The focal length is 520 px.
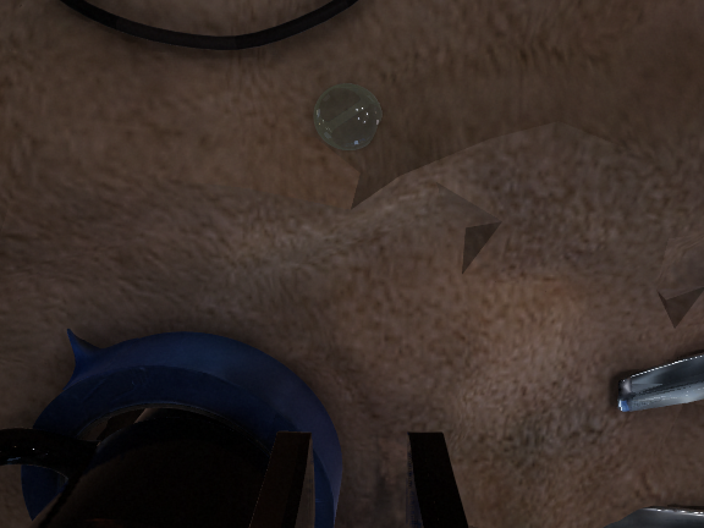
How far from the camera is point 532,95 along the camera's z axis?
5.49 inches

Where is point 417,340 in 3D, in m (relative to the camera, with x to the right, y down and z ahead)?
(0.022, 0.026, 0.175)

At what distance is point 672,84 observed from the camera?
140 mm

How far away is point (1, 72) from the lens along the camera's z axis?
0.501ft

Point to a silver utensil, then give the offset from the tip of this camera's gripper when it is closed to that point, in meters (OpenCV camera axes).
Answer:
(688, 388), offset (0.114, 0.001, 0.071)

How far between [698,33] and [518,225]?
72 millimetres

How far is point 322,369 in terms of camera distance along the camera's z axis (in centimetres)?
18.8

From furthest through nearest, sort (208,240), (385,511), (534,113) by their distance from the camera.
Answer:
(385,511)
(208,240)
(534,113)

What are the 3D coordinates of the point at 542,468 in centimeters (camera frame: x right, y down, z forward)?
(7.0, 7.6, 18.9)

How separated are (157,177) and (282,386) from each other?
0.255ft

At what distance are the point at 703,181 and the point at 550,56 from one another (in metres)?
0.054

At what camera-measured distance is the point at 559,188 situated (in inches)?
5.62

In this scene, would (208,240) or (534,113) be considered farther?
(208,240)

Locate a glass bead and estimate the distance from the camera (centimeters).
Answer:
[344,113], 14.7 centimeters

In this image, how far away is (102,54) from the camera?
143mm

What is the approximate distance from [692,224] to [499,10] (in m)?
0.081

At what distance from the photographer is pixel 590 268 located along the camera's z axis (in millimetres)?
161

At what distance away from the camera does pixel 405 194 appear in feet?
0.480

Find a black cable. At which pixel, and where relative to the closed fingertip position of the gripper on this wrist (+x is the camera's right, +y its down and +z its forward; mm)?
[88, 10], offset (-71, -108, 32)

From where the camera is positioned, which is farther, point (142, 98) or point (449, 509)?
point (142, 98)
